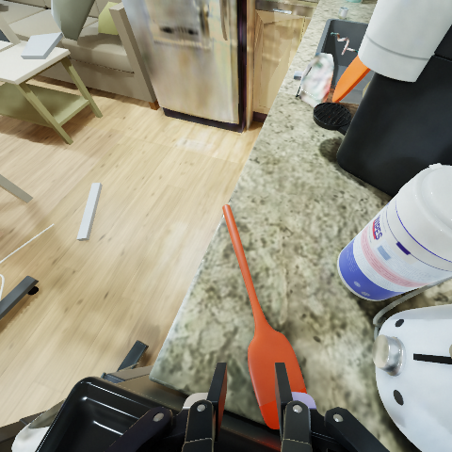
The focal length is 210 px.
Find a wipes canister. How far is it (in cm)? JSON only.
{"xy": [430, 236], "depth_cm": 19.6}
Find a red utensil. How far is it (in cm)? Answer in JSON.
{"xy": [272, 342], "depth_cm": 30.6}
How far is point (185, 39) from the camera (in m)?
1.356
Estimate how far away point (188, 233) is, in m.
1.357
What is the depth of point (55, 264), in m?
1.225
